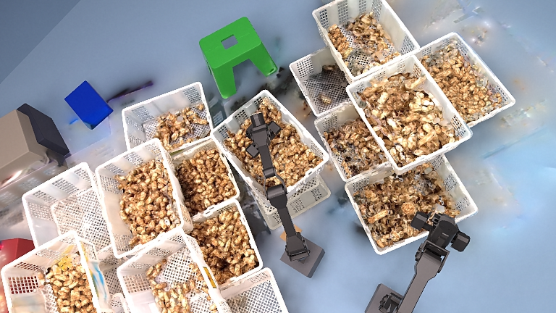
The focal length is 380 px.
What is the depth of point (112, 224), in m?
1.779
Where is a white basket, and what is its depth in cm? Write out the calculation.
Location: (443, 101)
Edges: (372, 134), (442, 91)
Apparent size = √((442 − 372)² + (134 − 91)²) = 82 px
Real size ≈ 36.2 cm
Distance = focal length × real size / apparent size = 380 × 36.2 / 82 = 167.8 cm
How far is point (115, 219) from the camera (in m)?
1.816
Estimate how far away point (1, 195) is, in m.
2.155
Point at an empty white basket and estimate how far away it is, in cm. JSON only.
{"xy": [38, 226], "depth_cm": 185.2}
